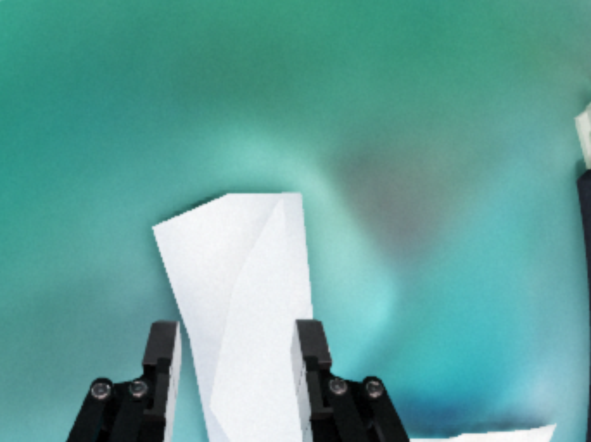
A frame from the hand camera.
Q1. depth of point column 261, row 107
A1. 6.6 in.

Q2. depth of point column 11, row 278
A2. 5.6 in.

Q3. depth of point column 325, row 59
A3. 6.9 in.

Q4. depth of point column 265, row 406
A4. 6.2 in.

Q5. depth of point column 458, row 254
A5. 8.1 in.

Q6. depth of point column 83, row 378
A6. 6.2 in.

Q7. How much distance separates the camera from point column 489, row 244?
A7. 8.4 in.

